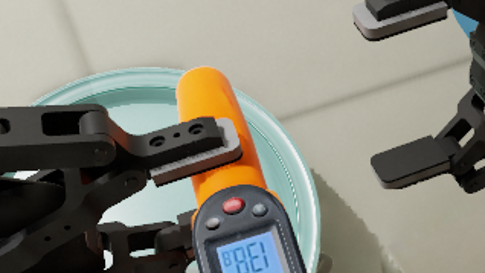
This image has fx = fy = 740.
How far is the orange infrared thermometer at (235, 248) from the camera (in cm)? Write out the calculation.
Real span ≈ 3.8 cm
Edges: (195, 258), (294, 234)
Span in the image = √((294 - 195)² + (258 - 234)²) = 102 px
Distance = focal length · real span / span in the image = 740 · 3.8 / 102 = 27.6 cm
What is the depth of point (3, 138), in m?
0.262
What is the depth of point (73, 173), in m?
0.295
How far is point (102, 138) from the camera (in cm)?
27.2
